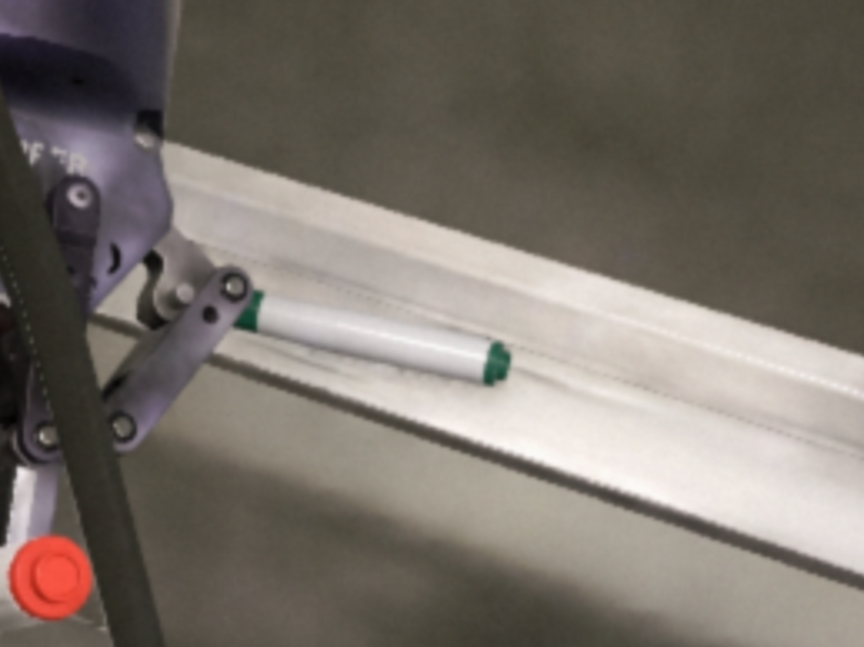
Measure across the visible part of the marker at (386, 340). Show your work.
Physical size ≈ 9.6 cm
Edge pixels: (257, 311), (510, 368)
Size in pixels = √((510 - 257)² + (368 - 311)²) = 259 px
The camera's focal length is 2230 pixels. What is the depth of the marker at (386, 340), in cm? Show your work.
Depth = focal length × physical size / size in pixels = 2230 × 9.6 / 259 = 82.7 cm
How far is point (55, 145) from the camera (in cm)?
53.4
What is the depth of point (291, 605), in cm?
141.7
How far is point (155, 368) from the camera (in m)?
0.53
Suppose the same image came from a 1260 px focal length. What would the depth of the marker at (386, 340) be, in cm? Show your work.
Depth = focal length × physical size / size in pixels = 1260 × 9.6 / 259 = 46.7 cm
